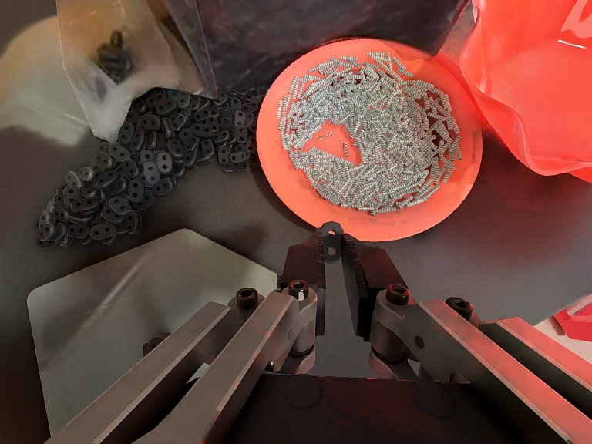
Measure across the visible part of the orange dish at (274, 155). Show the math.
True size ≈ 19.9 cm
Edge pixels: (261, 104), (476, 177)
Size in pixels = √((476 - 261)² + (177 - 104)²) = 227 px
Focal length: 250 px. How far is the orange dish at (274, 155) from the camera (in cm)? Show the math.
Depth = focal length · true size / size in pixels = 250 · 19.9 / 227 = 21.9 cm
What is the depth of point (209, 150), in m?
0.240
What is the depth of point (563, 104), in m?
0.234
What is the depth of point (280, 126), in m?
0.235
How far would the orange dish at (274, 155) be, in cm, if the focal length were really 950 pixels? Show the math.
Depth = focal length · true size / size in pixels = 950 · 19.9 / 227 = 83.3 cm
